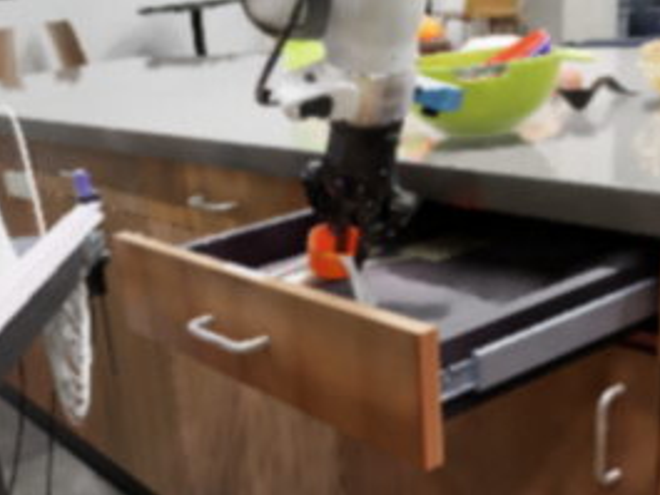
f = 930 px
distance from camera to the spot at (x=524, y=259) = 109.9 centimeters
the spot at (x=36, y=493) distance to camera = 222.9 centimeters
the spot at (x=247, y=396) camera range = 155.3 centimeters
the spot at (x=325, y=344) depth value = 79.3 centimeters
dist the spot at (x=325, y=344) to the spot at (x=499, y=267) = 35.0 centimeters
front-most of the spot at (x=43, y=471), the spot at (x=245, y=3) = the spot at (x=245, y=3)
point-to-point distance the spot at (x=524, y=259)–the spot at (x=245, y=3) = 43.2 centimeters
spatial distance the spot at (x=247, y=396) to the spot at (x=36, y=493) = 97.4 centimeters
